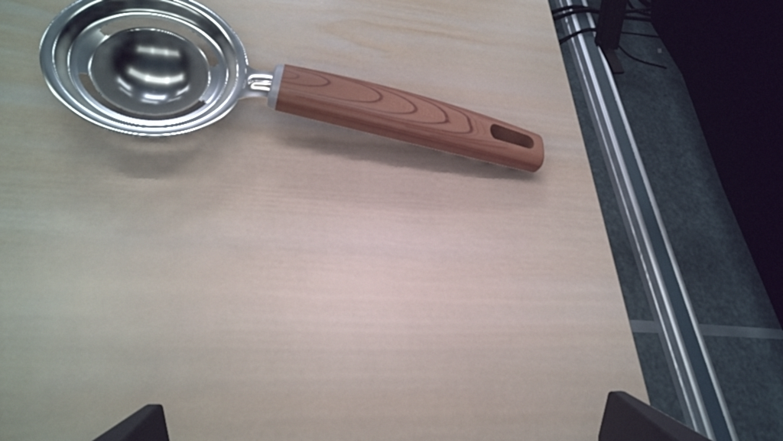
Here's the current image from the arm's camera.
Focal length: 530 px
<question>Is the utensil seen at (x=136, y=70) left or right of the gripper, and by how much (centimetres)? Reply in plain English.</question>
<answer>Roughly 9.9 centimetres to the left for the utensil seen at (x=136, y=70).</answer>
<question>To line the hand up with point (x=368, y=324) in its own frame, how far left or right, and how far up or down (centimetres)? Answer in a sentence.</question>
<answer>Aligning the claw with point (x=368, y=324) in the gripper frame takes 0.4 centimetres to the left and 3.2 centimetres down.</answer>
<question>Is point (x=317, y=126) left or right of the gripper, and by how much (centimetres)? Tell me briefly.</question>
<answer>Roughly 2.6 centimetres to the left for point (x=317, y=126).</answer>
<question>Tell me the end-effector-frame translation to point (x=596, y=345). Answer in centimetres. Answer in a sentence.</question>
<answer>The hand-frame displacement from the fingertips to point (x=596, y=345) is 8.6 centimetres to the right, 4.9 centimetres down and 8.7 centimetres forward.</answer>
